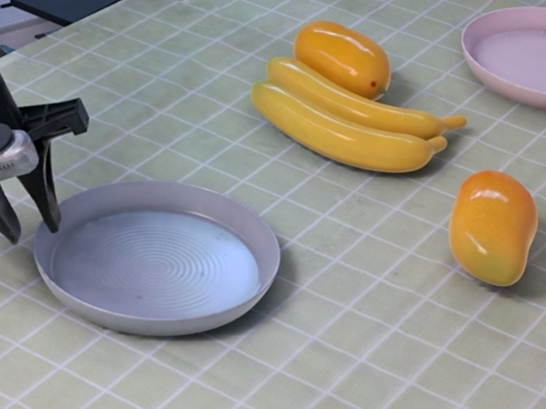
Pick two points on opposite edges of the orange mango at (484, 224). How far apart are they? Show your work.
Actual size ≈ 6.4 cm
Edge pixels: (451, 214), (532, 239)
Size in the image = sqrt((532 - 451)^2 + (239 - 214)^2) = 85 px
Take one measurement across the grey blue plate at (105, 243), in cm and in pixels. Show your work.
Actual size ≈ 18.4 cm
Edge pixels: (34, 257), (280, 257)
Size in the image = 280 - 34 = 246 px
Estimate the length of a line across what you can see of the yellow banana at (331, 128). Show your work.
Actual size ≈ 16.6 cm
Edge pixels: (252, 102), (428, 161)
Size in the image = sqrt((428 - 252)^2 + (161 - 102)^2) = 186 px
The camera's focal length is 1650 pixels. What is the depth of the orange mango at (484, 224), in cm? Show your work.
Depth = focal length * actual size / size in the image = 1650 * 6.4 / 85 = 124.2 cm
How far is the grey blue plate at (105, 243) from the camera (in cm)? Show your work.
Depth = focal length * actual size / size in the image = 1650 * 18.4 / 246 = 123.4 cm
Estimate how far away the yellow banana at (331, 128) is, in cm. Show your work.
Depth = focal length * actual size / size in the image = 1650 * 16.6 / 186 = 147.3 cm
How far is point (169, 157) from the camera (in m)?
1.386
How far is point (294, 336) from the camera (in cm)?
118.5
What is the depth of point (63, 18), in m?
1.603
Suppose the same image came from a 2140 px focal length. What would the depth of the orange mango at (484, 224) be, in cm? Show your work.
Depth = focal length * actual size / size in the image = 2140 * 6.4 / 85 = 161.1 cm
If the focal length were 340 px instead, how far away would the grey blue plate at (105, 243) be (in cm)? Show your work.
Depth = focal length * actual size / size in the image = 340 * 18.4 / 246 = 25.4 cm
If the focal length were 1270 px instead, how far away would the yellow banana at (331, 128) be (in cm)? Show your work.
Depth = focal length * actual size / size in the image = 1270 * 16.6 / 186 = 113.3 cm
